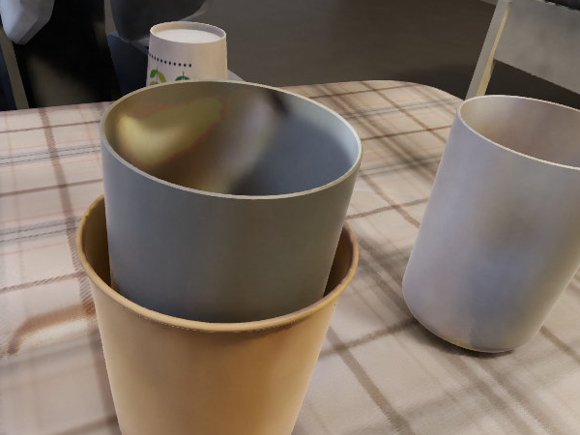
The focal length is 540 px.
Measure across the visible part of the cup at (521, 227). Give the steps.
Real size ≈ 12.0 cm
Edge pixels: (480, 351), (562, 104)
Size in the image = sqrt((562 - 480)^2 + (351 - 104)^2) = 260 px
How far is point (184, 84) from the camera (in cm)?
17.5
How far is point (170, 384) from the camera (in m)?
0.160
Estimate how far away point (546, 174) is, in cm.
19.8
